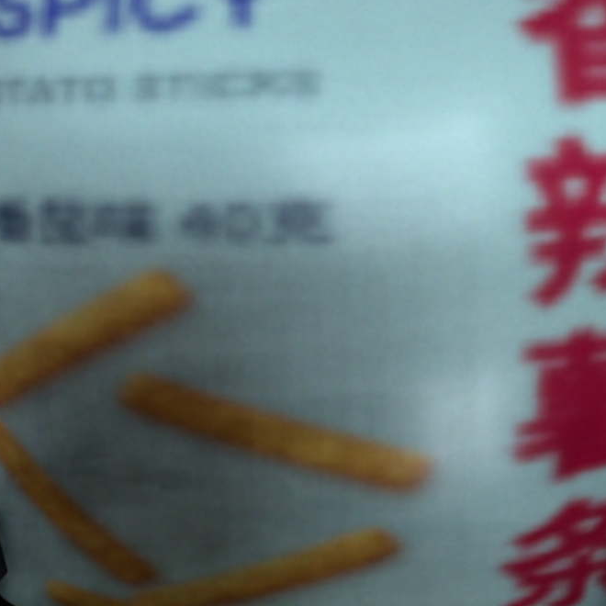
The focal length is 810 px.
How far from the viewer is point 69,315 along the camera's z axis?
0.082m

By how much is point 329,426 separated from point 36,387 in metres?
0.031

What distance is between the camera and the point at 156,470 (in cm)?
8.5

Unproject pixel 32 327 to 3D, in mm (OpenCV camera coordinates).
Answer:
(-28, 3, 84)

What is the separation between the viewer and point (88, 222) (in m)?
0.080

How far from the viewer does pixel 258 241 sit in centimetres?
7.8

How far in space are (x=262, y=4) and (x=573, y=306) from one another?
43mm

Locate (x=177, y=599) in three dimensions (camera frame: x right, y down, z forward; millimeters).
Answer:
(-14, 34, 92)

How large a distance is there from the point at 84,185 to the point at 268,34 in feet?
0.076

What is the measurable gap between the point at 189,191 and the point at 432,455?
0.118 ft

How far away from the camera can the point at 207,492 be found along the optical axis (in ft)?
0.278

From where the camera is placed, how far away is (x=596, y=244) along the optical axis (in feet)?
0.264

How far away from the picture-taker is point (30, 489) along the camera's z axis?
91 millimetres

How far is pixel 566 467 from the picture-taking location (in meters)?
0.085

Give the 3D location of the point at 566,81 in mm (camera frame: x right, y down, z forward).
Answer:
(26, -22, 80)

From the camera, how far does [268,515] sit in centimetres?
8.5

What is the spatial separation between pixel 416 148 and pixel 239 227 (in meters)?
0.019
